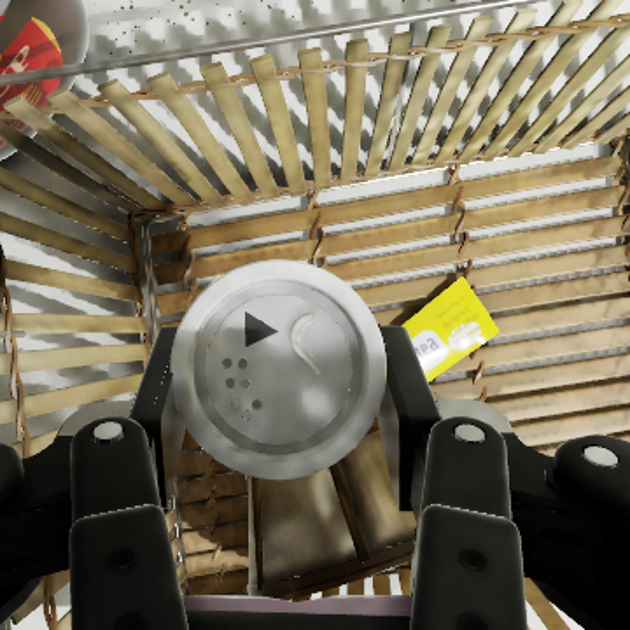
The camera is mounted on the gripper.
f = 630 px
Where does the yellow packet sit, left or right, with respect to the gripper?
A) right
B) left
A
Tell me how much farther the gripper must advance to line up with the yellow packet.
A) 0.033 meters
B) 0.127 meters
C) 0.065 meters
B
